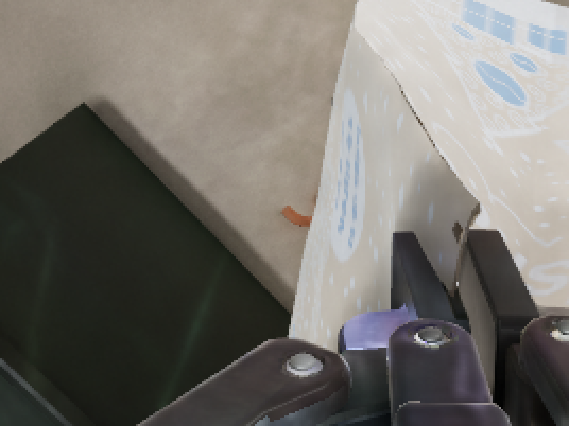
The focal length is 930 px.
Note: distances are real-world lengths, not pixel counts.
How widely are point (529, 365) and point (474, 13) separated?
306 mm

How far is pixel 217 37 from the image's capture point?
155.4 centimetres

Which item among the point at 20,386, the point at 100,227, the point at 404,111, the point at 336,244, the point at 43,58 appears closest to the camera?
the point at 404,111

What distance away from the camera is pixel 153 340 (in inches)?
50.63

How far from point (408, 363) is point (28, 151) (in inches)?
51.37

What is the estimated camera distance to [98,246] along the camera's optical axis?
1335mm

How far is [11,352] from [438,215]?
939 mm

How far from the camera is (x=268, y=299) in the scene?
167.8cm

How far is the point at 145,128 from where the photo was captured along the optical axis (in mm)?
1622

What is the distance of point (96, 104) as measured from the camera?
1.617m

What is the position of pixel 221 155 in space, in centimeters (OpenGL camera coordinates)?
(-10.9, 10.0, -162.5)

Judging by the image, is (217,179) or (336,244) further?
(217,179)

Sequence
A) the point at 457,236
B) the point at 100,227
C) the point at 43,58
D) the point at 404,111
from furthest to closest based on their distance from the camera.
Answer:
the point at 43,58 > the point at 100,227 > the point at 404,111 > the point at 457,236

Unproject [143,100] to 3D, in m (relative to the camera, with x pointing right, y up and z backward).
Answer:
(-0.241, 0.193, -1.605)

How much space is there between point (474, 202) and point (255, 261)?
1556mm

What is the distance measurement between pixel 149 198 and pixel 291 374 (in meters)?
1.473

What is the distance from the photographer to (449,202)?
14.4 cm

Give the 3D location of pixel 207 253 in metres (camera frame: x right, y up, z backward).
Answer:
(-0.132, -0.069, -1.603)

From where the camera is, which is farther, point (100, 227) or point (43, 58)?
point (43, 58)

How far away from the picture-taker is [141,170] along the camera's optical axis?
161.6 cm

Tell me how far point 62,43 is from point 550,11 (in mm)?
1264

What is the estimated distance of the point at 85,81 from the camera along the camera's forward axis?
63.17 inches
